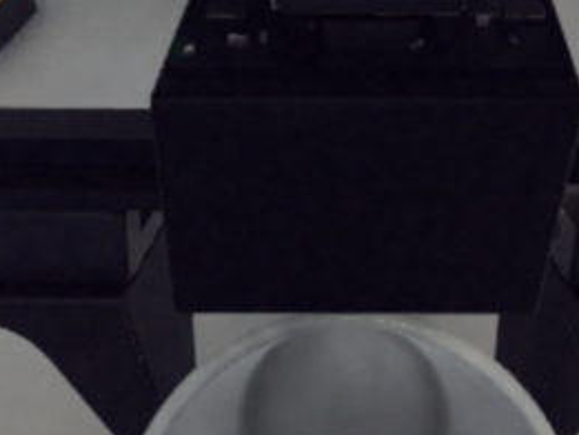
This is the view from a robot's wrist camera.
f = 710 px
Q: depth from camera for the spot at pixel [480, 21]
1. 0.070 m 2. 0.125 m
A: 1
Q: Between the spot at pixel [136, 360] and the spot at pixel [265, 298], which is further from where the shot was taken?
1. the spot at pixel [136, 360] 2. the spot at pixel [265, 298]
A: 1
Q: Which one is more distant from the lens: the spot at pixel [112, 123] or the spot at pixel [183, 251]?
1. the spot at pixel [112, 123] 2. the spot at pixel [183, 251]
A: 1
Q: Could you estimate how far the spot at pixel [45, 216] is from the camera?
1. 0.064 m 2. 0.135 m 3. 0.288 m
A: 2
